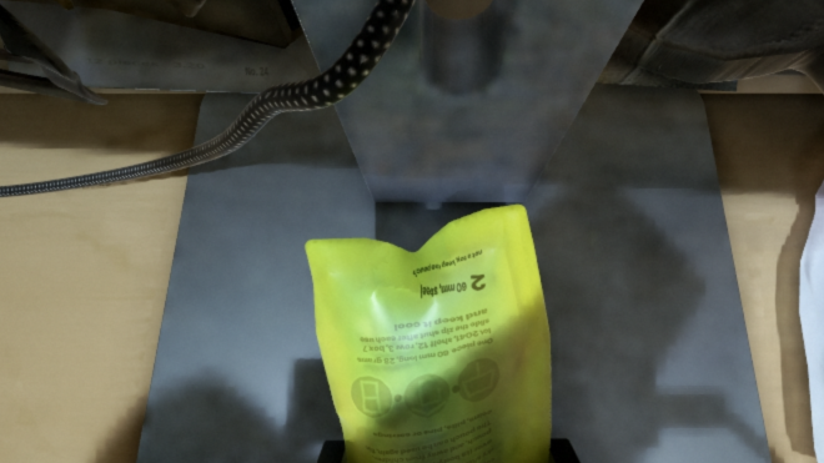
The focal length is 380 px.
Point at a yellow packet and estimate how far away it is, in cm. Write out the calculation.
Position in the image: (480, 438)
Edge pixels: (332, 398), (550, 360)
Span in the image = sqrt((550 - 332)**2 + (398 - 360)**2) = 221 px
Actual span ~ 6.1 cm
Distance = focal length * actual span / span in the image = 380 * 6.1 / 221 = 10.5 cm
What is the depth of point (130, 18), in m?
0.194
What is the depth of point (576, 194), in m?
0.174
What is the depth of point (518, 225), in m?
0.093
